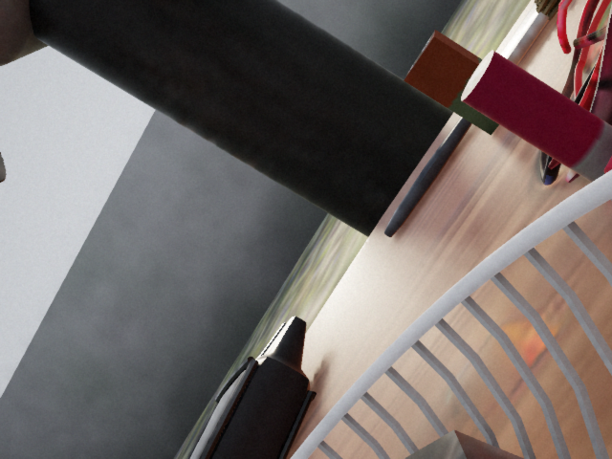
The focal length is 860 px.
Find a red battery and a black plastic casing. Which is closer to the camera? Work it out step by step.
Red battery: pixel (552, 113), depth ≈ 20.7 cm
Black plastic casing: pixel (273, 388), depth ≈ 43.4 cm
Depths: 20.7 < 43.4
Closer to the camera: red battery
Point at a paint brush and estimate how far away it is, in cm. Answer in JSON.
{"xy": [459, 128], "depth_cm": 44.8}
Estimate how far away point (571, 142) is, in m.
0.21
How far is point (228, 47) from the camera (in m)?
0.66
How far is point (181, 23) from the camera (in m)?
0.65
